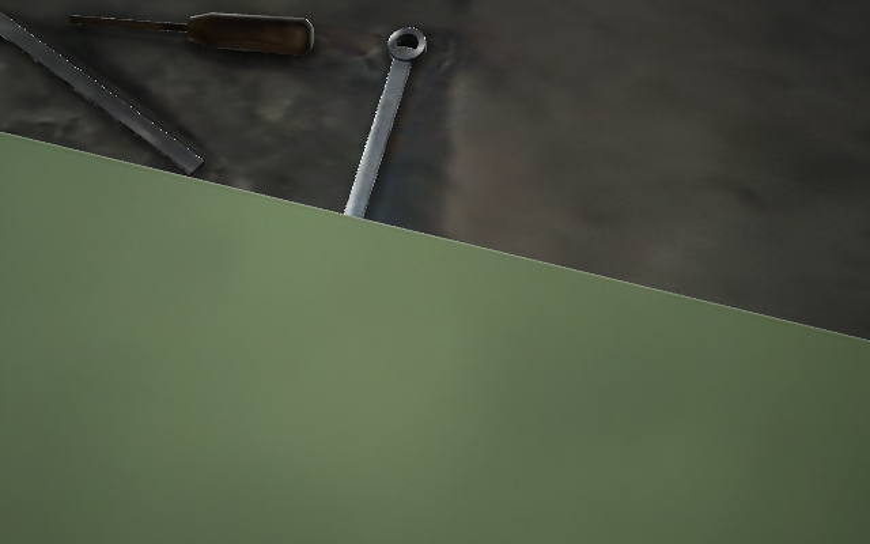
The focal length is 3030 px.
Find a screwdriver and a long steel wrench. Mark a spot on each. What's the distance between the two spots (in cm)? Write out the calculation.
Screwdriver: pixel (295, 33), depth ≈ 204.1 cm
Long steel wrench: pixel (384, 112), depth ≈ 202.3 cm
Offset in the image plane ≈ 8.1 cm
Depth offset = 204.1 - 202.3 = 1.8 cm
Total distance = √(offset in the image plane² + depth offset²) = √(8.1² + 1.8²) = 8.3 cm
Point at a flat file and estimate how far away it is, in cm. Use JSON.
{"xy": [177, 151], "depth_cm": 202.4}
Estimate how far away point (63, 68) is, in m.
2.069
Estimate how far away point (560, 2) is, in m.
2.061
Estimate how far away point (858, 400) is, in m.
0.928
